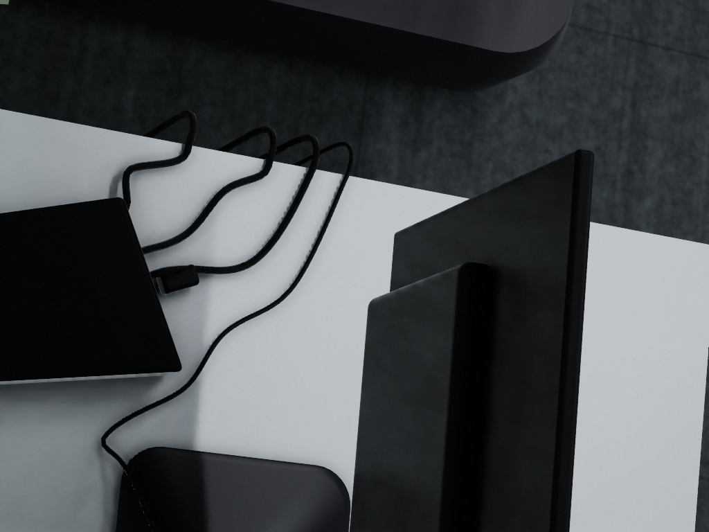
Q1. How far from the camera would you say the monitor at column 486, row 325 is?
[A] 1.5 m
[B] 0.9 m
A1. [A] 1.5 m

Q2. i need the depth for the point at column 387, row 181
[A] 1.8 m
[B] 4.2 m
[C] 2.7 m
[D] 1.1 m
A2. [C] 2.7 m

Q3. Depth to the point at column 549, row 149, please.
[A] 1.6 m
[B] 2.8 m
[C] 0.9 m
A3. [B] 2.8 m

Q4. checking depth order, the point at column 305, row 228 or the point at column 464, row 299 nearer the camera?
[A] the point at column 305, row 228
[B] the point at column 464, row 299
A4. [B] the point at column 464, row 299

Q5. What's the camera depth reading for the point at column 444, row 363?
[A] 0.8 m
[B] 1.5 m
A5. [B] 1.5 m

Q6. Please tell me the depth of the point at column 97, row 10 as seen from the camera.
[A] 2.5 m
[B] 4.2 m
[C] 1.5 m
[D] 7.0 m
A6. [A] 2.5 m

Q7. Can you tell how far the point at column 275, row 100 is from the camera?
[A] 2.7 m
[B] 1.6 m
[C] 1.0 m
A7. [A] 2.7 m

